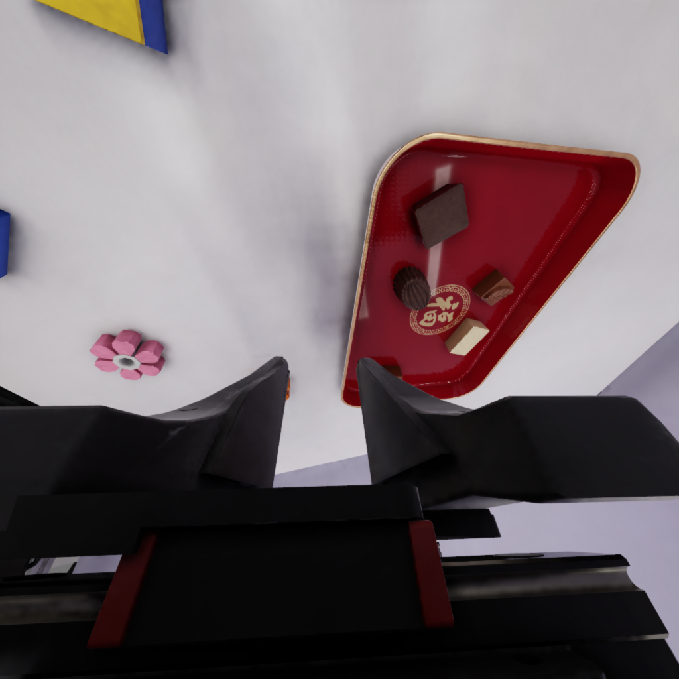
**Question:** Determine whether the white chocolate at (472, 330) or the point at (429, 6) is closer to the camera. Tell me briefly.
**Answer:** Closer: the point at (429, 6)

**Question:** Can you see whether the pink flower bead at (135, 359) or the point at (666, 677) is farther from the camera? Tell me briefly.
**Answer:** The pink flower bead at (135, 359).

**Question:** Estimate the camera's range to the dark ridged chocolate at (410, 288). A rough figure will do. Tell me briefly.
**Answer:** Roughly 0.18 m from the viewpoint.

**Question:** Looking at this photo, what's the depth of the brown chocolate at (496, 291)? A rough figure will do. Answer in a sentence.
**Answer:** Its depth is about 0.19 m.

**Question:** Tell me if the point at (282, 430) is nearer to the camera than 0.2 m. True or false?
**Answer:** False.

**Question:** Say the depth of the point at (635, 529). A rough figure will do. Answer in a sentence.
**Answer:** I'd estimate 0.34 m.

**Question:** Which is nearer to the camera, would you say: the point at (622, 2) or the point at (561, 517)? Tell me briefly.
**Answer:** The point at (622, 2), I think.

